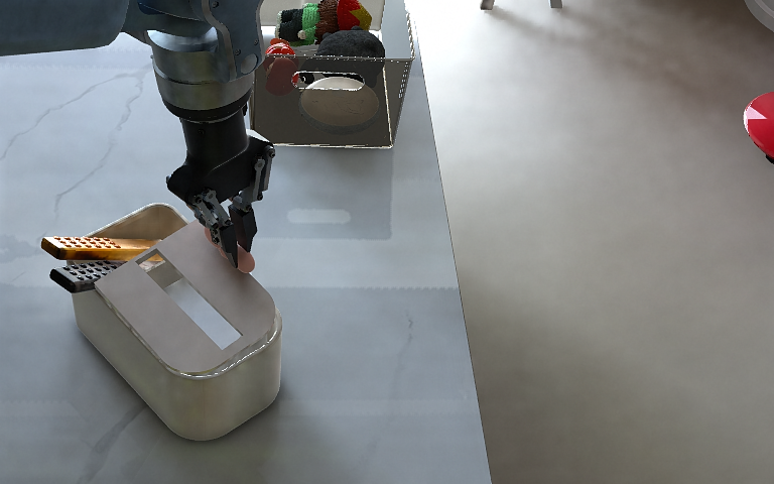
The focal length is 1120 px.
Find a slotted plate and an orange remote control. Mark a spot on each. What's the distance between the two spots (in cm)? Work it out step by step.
Slotted plate: at (197, 355), depth ≈ 95.1 cm
Orange remote control: at (110, 246), depth ≈ 107.6 cm
Difference across the image ≈ 13.9 cm
Depth difference = 107.6 − 95.1 = 12.5 cm
Straight-line distance = √(difference across the image² + depth difference²) = √(13.9² + 12.5²) = 18.7 cm
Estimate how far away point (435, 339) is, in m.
1.173
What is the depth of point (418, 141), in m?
1.401
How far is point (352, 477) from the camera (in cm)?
104.4
